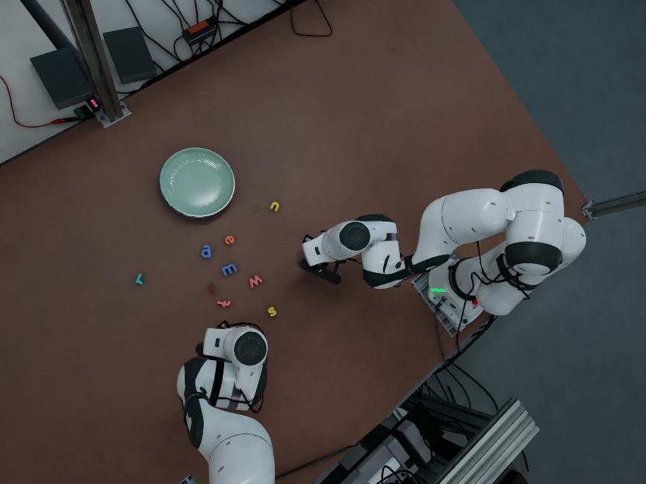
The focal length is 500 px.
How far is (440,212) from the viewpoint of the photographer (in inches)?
39.95

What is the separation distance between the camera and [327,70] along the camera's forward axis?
1.60m

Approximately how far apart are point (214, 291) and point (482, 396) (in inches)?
62.92

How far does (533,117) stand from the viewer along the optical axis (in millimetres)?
2725

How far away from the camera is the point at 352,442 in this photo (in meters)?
1.45

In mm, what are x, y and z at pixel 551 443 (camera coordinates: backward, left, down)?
(-2468, -1165, 1028)

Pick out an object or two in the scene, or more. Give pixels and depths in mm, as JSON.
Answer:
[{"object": "green plate", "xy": [193, 187], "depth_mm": 1409}, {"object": "green electronic component", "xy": [87, 108], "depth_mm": 1386}]

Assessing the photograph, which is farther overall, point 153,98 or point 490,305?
point 153,98

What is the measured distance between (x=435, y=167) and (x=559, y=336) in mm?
1470

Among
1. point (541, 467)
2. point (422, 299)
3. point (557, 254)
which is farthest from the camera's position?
point (541, 467)

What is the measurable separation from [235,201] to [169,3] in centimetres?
62.8

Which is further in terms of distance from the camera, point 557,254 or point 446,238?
point 446,238

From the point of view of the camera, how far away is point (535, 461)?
2.43 metres

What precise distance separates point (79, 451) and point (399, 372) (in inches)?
35.01

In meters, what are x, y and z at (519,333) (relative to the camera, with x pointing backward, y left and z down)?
(-2.508, -1.016, 0.475)

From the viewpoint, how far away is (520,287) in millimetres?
1170

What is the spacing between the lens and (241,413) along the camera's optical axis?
54.54 inches

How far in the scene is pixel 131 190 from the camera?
54.79 inches
